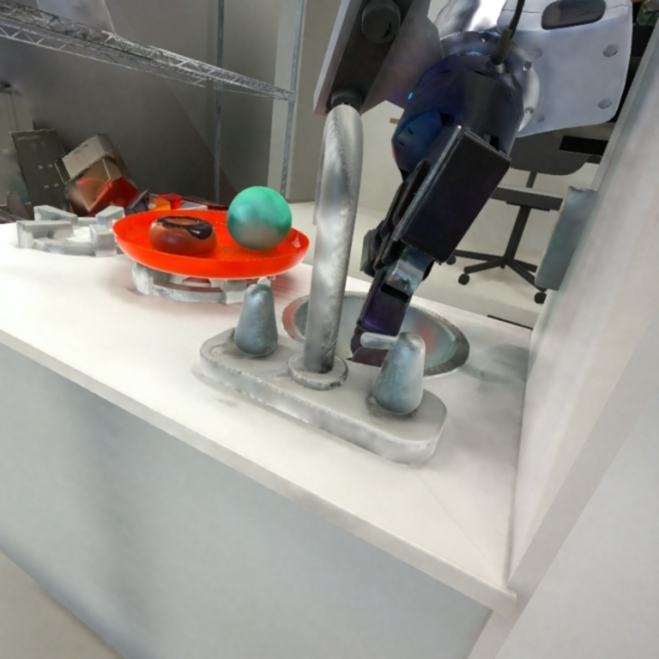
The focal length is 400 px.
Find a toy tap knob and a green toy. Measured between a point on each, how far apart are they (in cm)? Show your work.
Toy tap knob: at (403, 374), depth ≈ 20.9 cm
Green toy: at (263, 225), depth ≈ 38.3 cm
Offset in the image plane ≈ 16.0 cm
Depth offset = 38.3 - 20.9 = 17.4 cm
Total distance = √(offset in the image plane² + depth offset²) = √(16.0² + 17.4²) = 23.6 cm
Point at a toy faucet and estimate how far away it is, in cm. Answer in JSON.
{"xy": [306, 393], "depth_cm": 22.5}
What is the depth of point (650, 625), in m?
0.13
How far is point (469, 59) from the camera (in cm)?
23.8
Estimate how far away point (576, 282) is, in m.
0.24
